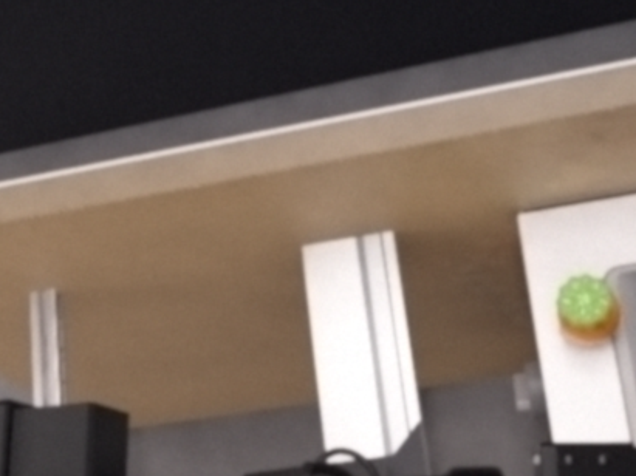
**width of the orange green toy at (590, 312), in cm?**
Approximately 3.9 cm.

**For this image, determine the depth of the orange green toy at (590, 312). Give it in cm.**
Approximately 78.2 cm.

